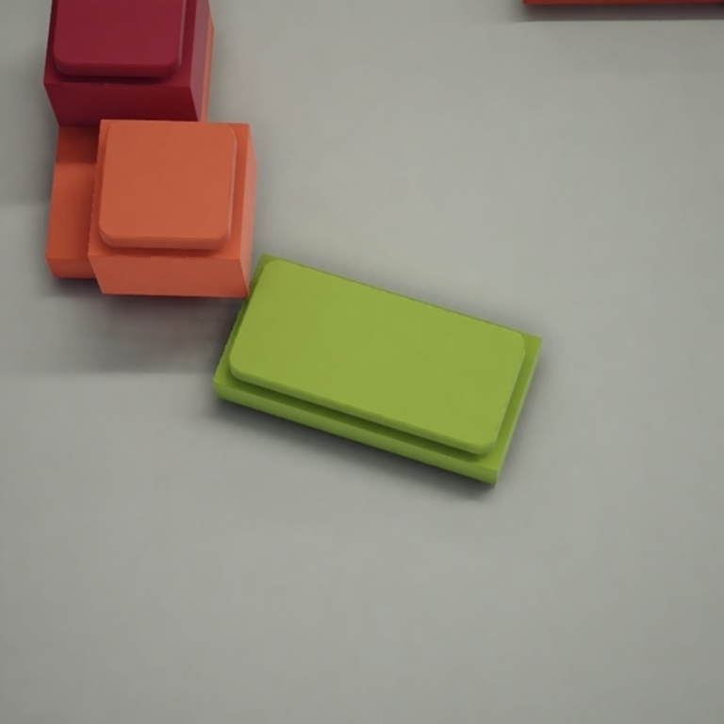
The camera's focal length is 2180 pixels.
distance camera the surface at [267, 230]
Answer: 0.477 metres.
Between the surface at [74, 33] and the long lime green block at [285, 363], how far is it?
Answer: 0.082 metres.
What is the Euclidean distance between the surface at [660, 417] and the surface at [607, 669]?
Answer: 0.056 metres.
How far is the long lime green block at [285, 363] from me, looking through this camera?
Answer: 0.451 metres.
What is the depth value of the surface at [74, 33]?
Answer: 0.456 metres.
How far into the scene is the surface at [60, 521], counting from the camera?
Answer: 0.456 metres.
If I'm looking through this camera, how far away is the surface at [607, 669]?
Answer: 0.441 metres.
